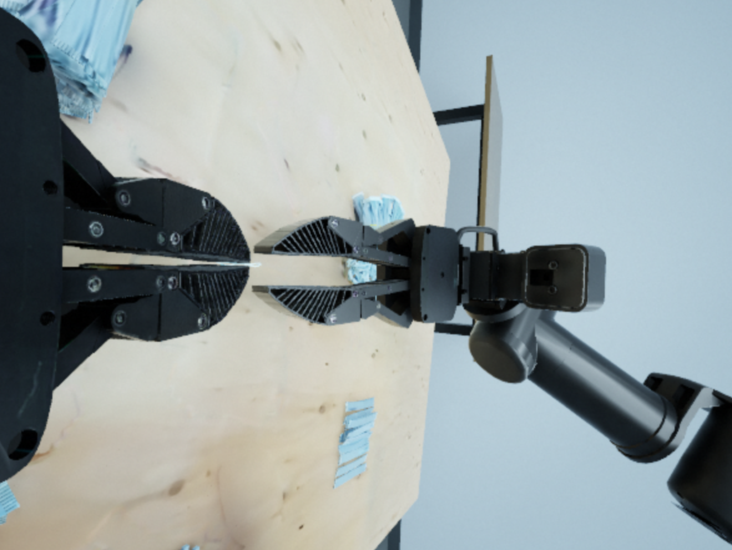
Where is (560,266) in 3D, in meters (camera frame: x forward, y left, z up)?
(0.247, -0.139, 0.006)

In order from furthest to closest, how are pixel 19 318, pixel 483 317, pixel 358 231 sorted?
pixel 483 317
pixel 358 231
pixel 19 318

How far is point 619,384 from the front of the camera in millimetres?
377

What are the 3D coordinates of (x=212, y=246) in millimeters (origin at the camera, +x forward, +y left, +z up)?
(149, 65, 12)

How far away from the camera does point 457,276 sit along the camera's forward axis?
11.90 inches

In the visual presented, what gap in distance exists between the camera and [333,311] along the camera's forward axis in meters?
0.237

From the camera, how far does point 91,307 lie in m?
0.103

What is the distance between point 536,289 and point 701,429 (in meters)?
0.308

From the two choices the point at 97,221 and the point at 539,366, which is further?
the point at 539,366

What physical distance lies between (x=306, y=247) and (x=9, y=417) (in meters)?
0.169

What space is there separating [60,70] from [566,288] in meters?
0.294

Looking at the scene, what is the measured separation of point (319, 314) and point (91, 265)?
5.23 inches

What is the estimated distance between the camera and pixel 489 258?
29.9cm

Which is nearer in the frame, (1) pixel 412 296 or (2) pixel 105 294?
(2) pixel 105 294

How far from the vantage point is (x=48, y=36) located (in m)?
0.127

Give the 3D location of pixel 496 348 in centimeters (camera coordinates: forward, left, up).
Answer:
(38.0, -14.4, -8.1)

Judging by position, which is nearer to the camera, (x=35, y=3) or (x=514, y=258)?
(x=35, y=3)

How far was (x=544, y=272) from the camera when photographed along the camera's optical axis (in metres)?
0.265

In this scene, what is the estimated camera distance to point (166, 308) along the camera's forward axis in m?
0.121

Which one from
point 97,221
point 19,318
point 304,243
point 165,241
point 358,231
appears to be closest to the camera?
point 19,318

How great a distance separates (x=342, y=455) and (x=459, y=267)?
274 millimetres

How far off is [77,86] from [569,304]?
294 millimetres

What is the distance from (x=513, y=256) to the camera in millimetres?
287
